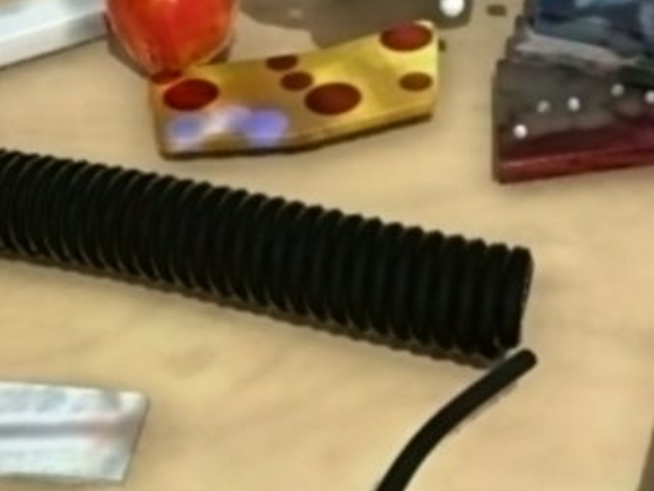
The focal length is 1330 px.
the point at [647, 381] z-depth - 11 in
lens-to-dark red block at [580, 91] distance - 13 in
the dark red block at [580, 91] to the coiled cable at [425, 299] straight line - 4 in
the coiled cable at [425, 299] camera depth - 11 in
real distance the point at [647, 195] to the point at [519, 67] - 2 in
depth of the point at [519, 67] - 14 in
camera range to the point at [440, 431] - 9 in
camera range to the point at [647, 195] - 13 in
